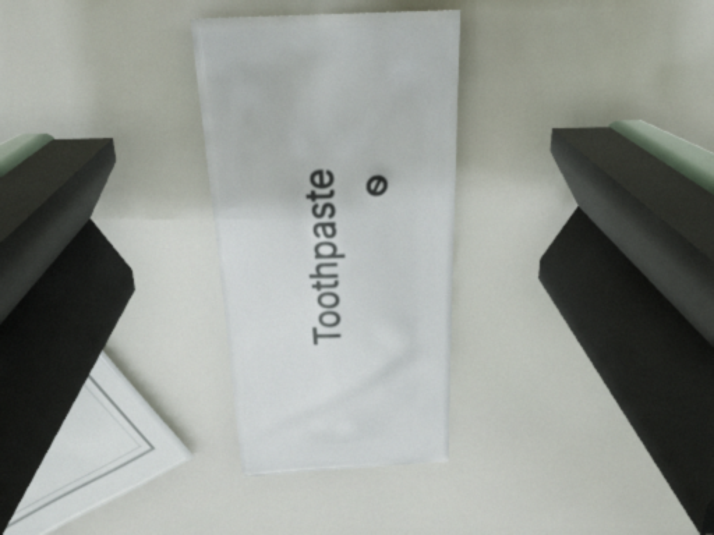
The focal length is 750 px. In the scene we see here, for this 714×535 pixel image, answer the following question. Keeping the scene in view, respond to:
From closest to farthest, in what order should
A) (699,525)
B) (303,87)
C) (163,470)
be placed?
(699,525) < (303,87) < (163,470)

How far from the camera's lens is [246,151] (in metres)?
0.117

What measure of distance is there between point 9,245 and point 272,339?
0.230 ft

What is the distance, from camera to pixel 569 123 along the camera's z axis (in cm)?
11.9

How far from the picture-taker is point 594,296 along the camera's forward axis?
0.086m

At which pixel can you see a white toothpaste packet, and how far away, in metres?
[292, 205], 0.119 metres

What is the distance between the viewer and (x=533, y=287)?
131mm

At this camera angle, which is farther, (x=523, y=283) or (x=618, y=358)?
(x=523, y=283)

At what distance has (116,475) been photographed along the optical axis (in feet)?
0.460

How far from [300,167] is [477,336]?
0.045m

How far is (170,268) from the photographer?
0.127 metres

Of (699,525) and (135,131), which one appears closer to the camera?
(699,525)

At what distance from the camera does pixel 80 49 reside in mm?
112

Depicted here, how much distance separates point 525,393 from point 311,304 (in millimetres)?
45

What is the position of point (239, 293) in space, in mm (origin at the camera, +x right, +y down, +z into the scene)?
(-20, 4, 128)

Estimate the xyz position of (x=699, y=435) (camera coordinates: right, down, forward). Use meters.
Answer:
(0.029, 0.014, 0.062)

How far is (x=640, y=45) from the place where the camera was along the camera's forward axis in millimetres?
114

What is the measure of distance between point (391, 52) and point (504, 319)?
0.168 ft
